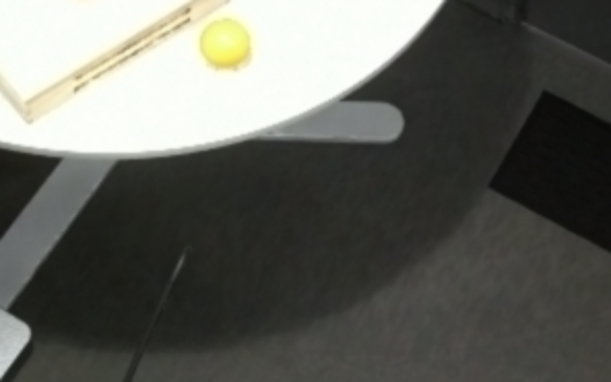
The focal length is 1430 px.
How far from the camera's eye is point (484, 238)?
2.49 metres

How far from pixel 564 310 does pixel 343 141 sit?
1.593 ft

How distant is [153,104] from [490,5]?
1169 millimetres

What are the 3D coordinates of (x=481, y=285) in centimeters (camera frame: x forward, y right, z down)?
(244.7, 30.2, 16.2)

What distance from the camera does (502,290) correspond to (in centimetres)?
244.7

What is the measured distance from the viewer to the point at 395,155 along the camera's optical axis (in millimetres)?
2555

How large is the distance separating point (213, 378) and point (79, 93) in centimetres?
77.5

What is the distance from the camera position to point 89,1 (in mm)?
1683

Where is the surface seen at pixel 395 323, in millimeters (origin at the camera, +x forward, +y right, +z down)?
(2399, 150, 221)

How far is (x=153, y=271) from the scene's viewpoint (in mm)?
2403

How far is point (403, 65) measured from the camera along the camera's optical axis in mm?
2651

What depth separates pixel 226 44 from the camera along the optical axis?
5.509 feet

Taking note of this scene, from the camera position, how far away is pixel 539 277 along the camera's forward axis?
2.46m

